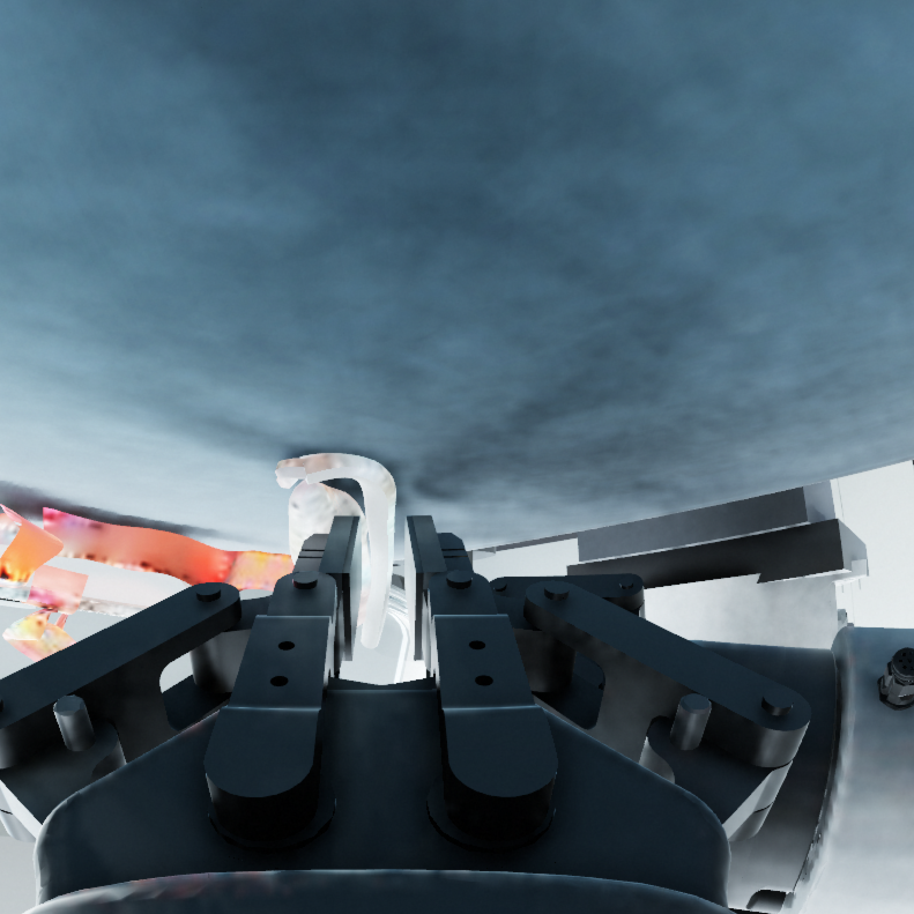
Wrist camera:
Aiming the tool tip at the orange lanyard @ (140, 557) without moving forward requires 9.5 cm to the left and 3.1 cm down.
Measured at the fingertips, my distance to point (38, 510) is 13.9 cm.
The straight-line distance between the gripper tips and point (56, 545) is 11.2 cm.
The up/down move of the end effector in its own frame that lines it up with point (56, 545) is 1.0 cm down.
